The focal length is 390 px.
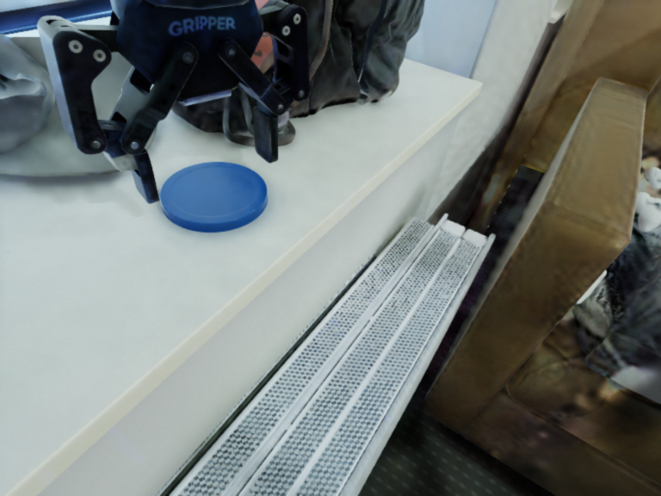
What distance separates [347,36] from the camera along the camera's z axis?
1.235ft

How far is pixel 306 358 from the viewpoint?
0.40 meters

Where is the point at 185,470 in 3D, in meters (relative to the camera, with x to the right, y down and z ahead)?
(-0.120, 0.184, 0.319)

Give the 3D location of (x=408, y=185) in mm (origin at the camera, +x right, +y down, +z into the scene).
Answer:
(104, -83, 513)

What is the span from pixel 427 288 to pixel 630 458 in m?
0.48

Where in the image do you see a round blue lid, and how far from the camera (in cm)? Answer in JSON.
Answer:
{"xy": [207, 208], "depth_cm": 27.5}

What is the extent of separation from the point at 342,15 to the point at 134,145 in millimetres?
247

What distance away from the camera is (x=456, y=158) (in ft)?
2.34

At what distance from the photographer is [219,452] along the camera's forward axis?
32.8cm

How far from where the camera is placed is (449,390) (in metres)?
0.80

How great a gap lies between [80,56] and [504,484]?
1084mm

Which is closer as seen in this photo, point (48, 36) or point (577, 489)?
point (48, 36)

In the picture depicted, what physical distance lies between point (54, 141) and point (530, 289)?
1.932 feet

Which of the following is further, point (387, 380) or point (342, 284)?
point (342, 284)

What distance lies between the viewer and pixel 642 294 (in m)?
0.56

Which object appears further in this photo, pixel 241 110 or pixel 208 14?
pixel 241 110

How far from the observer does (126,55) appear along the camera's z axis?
0.637 ft

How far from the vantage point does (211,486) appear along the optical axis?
1.014ft
